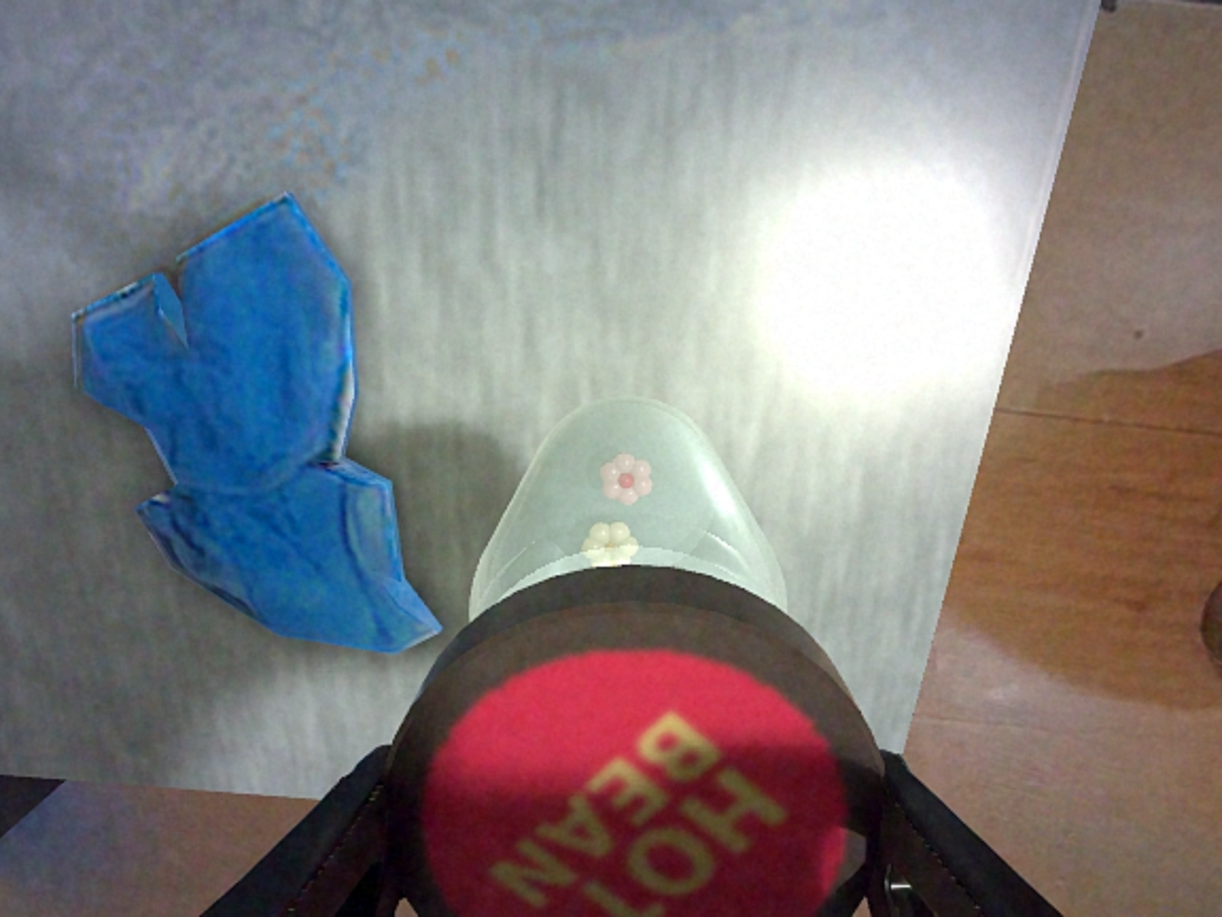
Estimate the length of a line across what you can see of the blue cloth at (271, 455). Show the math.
Physical span ≈ 15.2 cm
Edge pixels: (176, 257), (365, 649)
Span in pixels = sqrt((365 - 176)^2 + (649 - 257)^2) = 435 px
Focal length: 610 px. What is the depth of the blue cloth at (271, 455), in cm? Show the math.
Depth = focal length * physical span / span in pixels = 610 * 15.2 / 435 = 21.3 cm
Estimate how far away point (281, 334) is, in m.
0.20
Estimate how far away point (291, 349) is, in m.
0.20
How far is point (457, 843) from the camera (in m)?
0.09
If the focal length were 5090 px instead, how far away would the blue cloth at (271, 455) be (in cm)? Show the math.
Depth = focal length * physical span / span in pixels = 5090 * 15.2 / 435 = 177.9 cm
